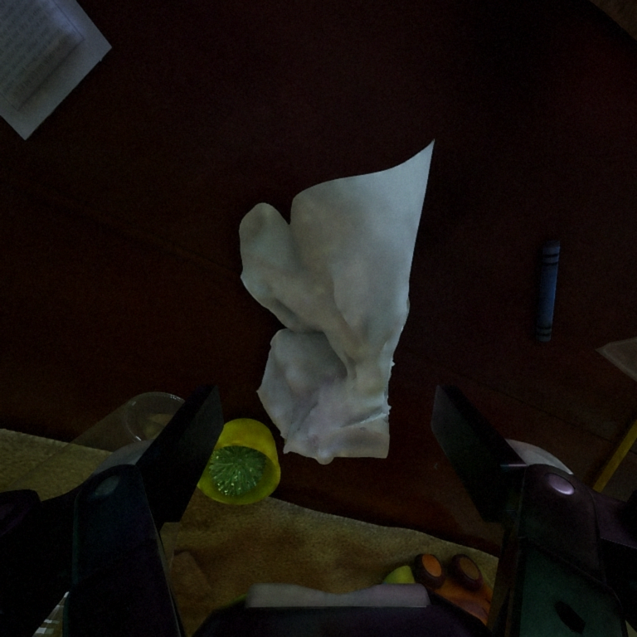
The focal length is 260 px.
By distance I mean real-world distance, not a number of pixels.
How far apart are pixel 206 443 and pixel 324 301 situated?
0.074 m

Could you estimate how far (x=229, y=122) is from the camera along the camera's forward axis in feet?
0.435

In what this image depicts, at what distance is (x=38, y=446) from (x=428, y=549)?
35.8 centimetres

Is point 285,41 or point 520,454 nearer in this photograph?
point 520,454

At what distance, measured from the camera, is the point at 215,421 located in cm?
9.8

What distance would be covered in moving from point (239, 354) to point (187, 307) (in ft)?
0.150

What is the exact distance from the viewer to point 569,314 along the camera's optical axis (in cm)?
18.9

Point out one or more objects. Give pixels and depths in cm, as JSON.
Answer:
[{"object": "yellow pencil", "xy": [611, 462], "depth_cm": 24.6}, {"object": "white napkin", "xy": [322, 380], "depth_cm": 16.0}, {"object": "blue crayon", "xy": [552, 261], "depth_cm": 16.6}]

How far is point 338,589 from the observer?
270 mm

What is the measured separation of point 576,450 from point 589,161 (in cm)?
25.2

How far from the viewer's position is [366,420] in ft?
0.450

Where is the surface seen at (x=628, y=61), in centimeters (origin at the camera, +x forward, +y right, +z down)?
(13.7, 16.5, -13.7)

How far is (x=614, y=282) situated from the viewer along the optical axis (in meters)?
0.183

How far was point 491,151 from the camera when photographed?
0.482 feet

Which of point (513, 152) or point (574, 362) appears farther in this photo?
point (574, 362)

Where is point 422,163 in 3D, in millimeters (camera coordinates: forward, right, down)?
(85, 35, -51)

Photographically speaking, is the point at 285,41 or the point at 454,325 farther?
the point at 454,325

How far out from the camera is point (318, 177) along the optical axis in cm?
14.5
